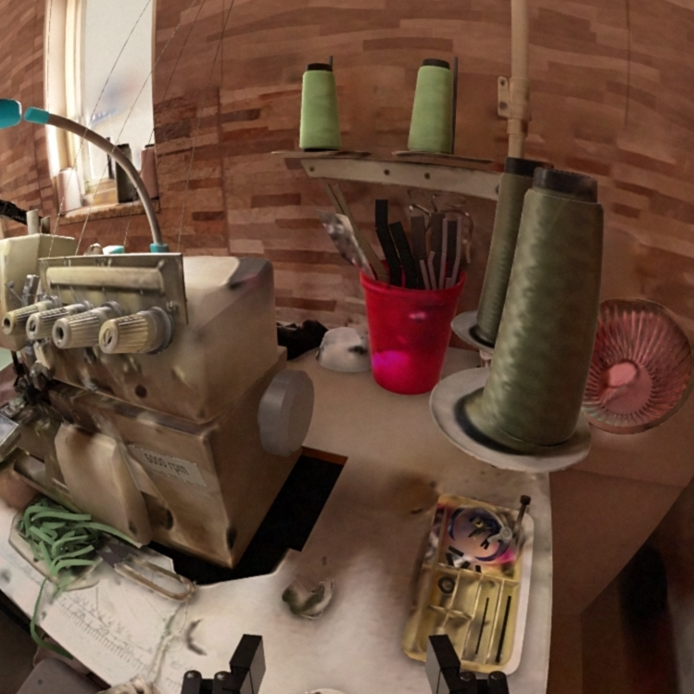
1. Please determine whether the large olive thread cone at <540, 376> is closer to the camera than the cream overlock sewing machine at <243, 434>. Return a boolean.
true
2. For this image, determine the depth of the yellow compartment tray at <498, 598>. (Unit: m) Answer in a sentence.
The distance between the lens and the yellow compartment tray at <498, 598> is 0.226 m.
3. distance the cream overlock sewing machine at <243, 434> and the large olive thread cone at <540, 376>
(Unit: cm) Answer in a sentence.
Going straight from the cream overlock sewing machine at <243, 434> to the large olive thread cone at <540, 376> covers 19.4 cm.
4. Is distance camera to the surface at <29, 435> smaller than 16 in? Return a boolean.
true
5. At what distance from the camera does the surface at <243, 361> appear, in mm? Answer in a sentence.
Seen from the camera, the surface at <243, 361> lies at a depth of 241 mm.
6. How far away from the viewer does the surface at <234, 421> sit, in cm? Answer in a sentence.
The surface at <234, 421> has a depth from the camera of 24.2 cm.
